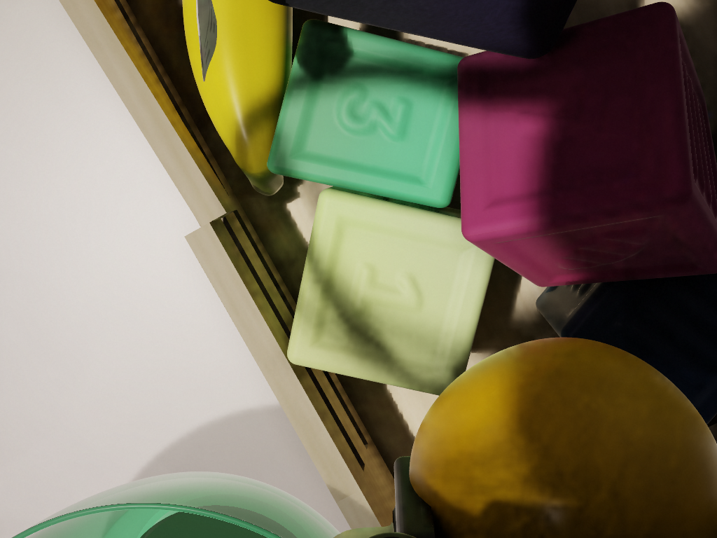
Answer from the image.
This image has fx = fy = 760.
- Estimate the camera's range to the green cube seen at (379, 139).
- 22 centimetres
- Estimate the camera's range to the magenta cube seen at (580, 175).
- 17 centimetres
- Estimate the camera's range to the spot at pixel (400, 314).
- 22 centimetres
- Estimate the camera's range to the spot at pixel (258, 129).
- 22 centimetres
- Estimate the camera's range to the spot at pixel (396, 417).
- 28 centimetres
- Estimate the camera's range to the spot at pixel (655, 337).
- 22 centimetres
